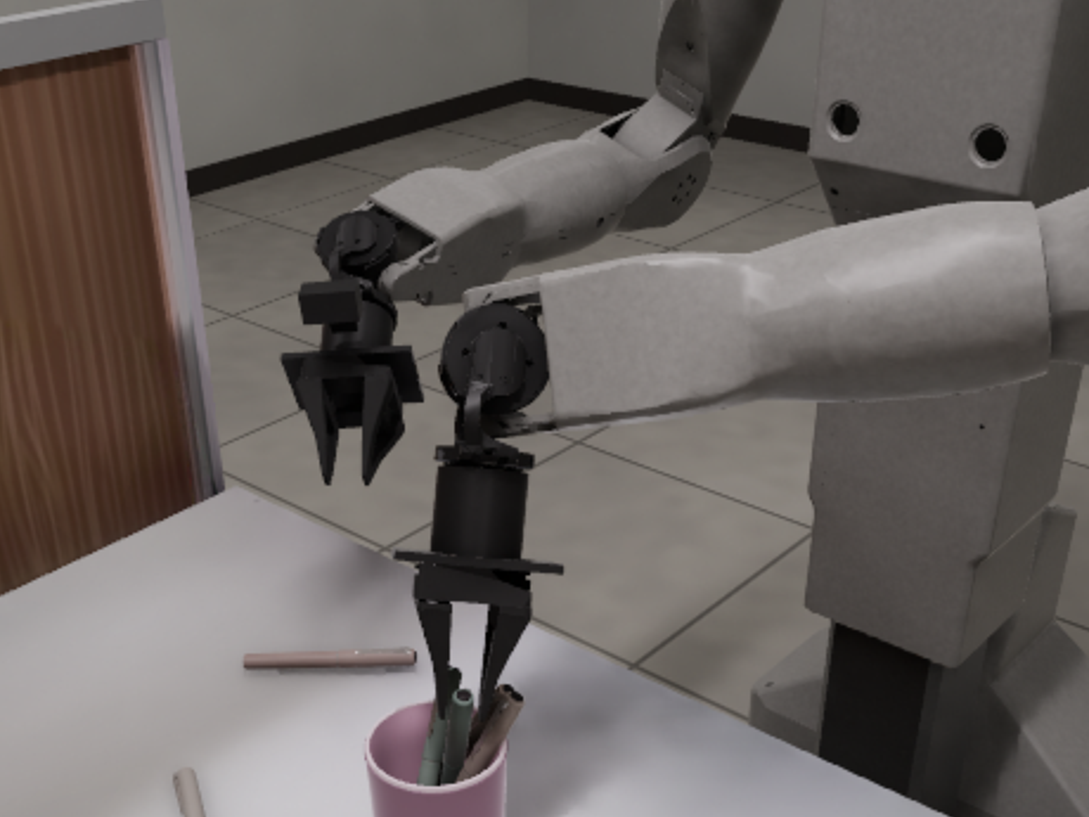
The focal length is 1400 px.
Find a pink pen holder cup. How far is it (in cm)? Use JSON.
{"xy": [408, 815], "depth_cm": 87.5}
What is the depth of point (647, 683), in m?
1.11
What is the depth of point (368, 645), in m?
1.16
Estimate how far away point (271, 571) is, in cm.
126.1
